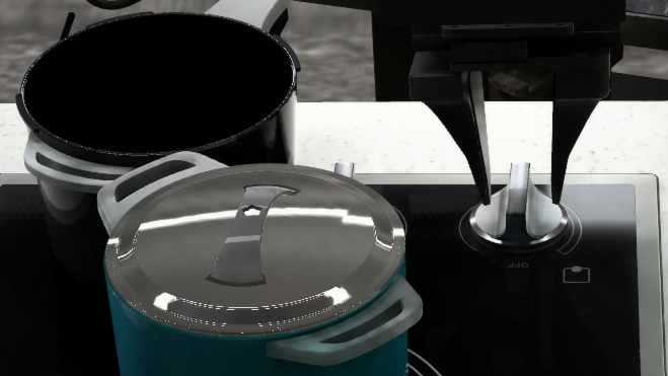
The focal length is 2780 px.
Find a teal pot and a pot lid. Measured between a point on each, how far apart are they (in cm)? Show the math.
Teal pot: at (164, 375), depth ≈ 101.7 cm
Pot lid: at (213, 243), depth ≈ 103.0 cm
Difference across the image ≈ 5.1 cm
Depth difference = 103.0 − 101.7 = 1.3 cm
Distance = √(difference across the image² + depth difference²) = √(5.1² + 1.3²) = 5.3 cm
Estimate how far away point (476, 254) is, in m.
1.17
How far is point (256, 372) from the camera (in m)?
1.00
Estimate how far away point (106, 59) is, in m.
1.20
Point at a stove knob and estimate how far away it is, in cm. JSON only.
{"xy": [518, 222], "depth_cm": 116.4}
